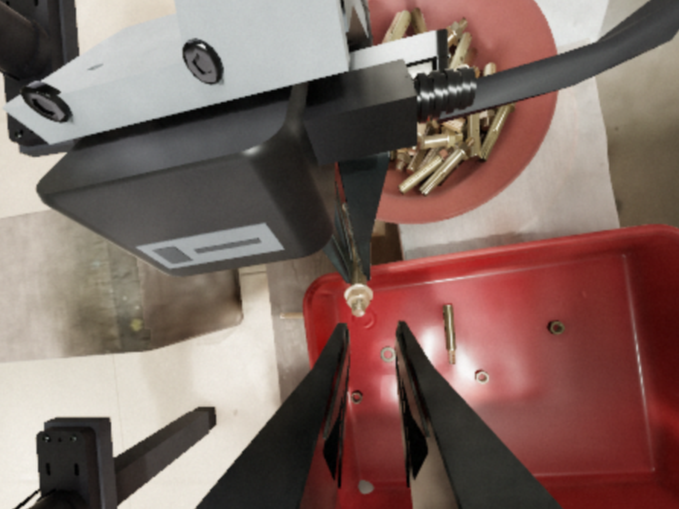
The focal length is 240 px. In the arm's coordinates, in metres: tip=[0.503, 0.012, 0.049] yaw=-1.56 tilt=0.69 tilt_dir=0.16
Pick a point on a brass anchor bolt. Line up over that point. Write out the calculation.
Brass anchor bolt: pixel (422, 176)
Where the gripper would land: (387, 305)
Gap right in the picture ≈ 0.034 m
Gap up in the picture ≈ 0.126 m
Picture right, in the arm's axes = (cos(yaw), sin(yaw)) = (cos(-1.56), sin(-1.56)) = (0.011, -1.000)
Picture up, in the arm's axes = (-sin(yaw), cos(yaw)) = (1.000, 0.011)
Move = gap right · picture right + gap up · picture up = 0.034 · (0.011, -1.000) + 0.126 · (1.000, 0.011) = (0.126, -0.033) m
Goal = tip + move = (0.503, 0.012) + (0.126, -0.033) = (0.629, -0.021) m
Distance to move = √(0.126² + (-0.033)²) = 0.130 m
Lined up before moving (within 0.02 m)? 0.130 ≥ 0.02, so no
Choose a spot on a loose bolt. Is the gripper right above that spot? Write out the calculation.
Loose bolt: pixel (449, 332)
Where the gripper would land: (387, 305)
Gap right in the picture ≈ 0.062 m
Gap up in the picture ≈ -0.026 m
Picture right, in the arm's axes = (cos(yaw), sin(yaw)) = (cos(-1.56), sin(-1.56)) = (0.011, -1.000)
Picture up, in the arm's axes = (-sin(yaw), cos(yaw)) = (1.000, 0.011)
Move = gap right · picture right + gap up · picture up = 0.062 · (0.011, -1.000) + (-0.026) · (1.000, 0.011) = (-0.025, -0.062) m
Goal = tip + move = (0.503, 0.012) + (-0.025, -0.062) = (0.478, -0.050) m
Distance to move = √((-0.025)² + (-0.062)²) = 0.067 m
Lined up (within 0.02 m)? 0.067 ≥ 0.02, so no
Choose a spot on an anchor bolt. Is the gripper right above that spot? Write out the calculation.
Anchor bolt: pixel (484, 153)
Where the gripper would land: (387, 305)
Gap right in the picture ≈ 0.090 m
Gap up in the picture ≈ 0.141 m
Picture right, in the arm's axes = (cos(yaw), sin(yaw)) = (cos(-1.56), sin(-1.56)) = (0.011, -1.000)
Picture up, in the arm's axes = (-sin(yaw), cos(yaw)) = (1.000, 0.011)
Move = gap right · picture right + gap up · picture up = 0.090 · (0.011, -1.000) + 0.141 · (1.000, 0.011) = (0.142, -0.088) m
Goal = tip + move = (0.503, 0.012) + (0.142, -0.088) = (0.645, -0.076) m
Distance to move = √(0.142² + (-0.088)²) = 0.167 m
Lined up (within 0.02 m)? 0.167 ≥ 0.02, so no
